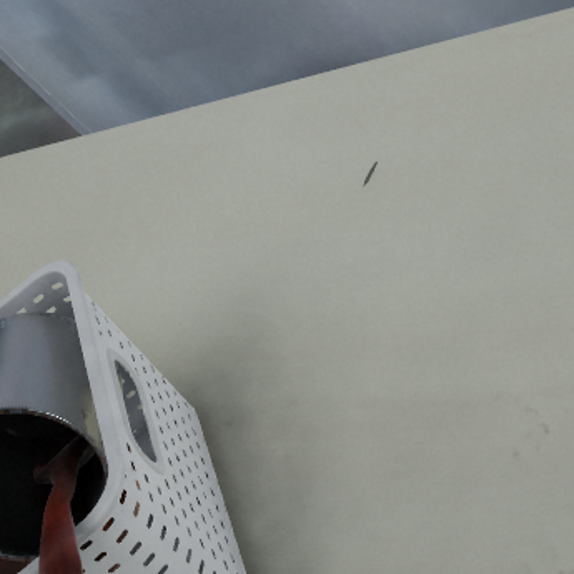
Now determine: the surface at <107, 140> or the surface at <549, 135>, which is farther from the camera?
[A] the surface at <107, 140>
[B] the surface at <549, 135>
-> [A]
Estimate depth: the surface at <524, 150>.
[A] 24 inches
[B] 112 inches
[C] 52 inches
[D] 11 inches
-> [A]
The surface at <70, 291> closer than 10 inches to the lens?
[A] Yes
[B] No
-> [B]
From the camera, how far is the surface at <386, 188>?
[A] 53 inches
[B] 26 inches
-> [B]
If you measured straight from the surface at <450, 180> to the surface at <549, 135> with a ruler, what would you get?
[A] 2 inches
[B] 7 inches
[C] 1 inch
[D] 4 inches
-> [A]
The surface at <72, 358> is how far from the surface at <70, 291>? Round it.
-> 1 inch
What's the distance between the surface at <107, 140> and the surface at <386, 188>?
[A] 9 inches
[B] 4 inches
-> [A]
